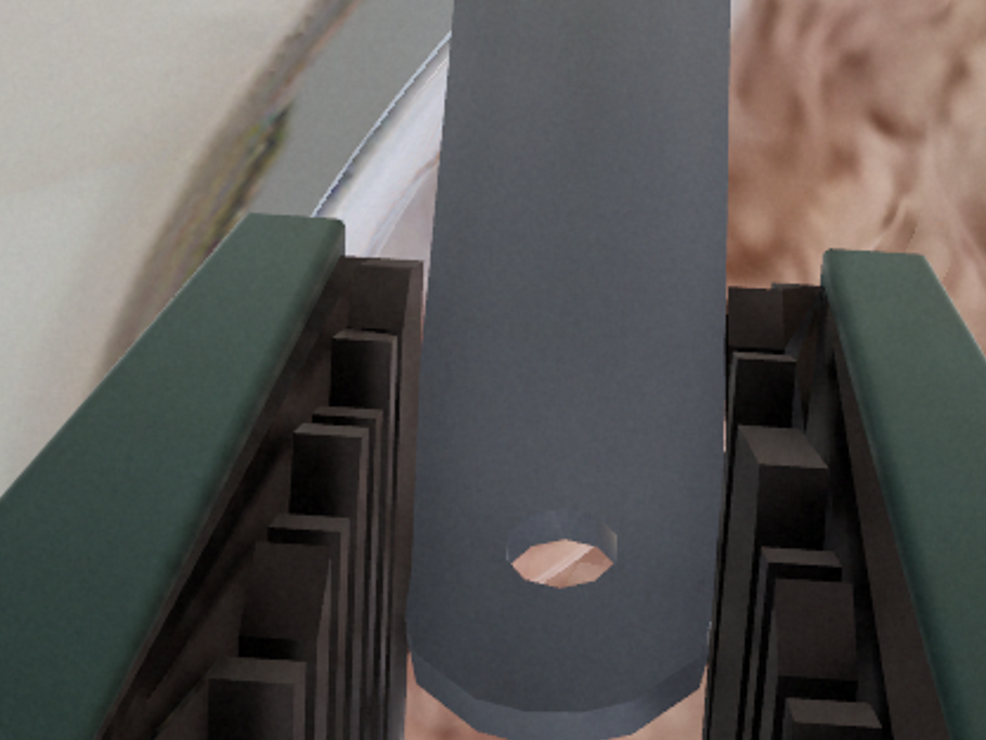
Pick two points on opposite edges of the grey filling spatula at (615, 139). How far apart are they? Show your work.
Physical span: about 1.6 cm
Edge pixels: (442, 129), (728, 146)
Span in the image = sqrt((728 - 442)^2 + (146 - 129)^2) = 287 px
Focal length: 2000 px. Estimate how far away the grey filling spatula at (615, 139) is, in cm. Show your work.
Distance = focal length * physical span / span in the image = 2000 * 1.6 / 287 = 11.1 cm
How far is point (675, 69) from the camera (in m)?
0.117
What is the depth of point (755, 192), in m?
0.254
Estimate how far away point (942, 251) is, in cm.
26.9
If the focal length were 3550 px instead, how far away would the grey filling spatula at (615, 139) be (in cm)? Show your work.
Distance = focal length * physical span / span in the image = 3550 * 1.6 / 287 = 19.8 cm
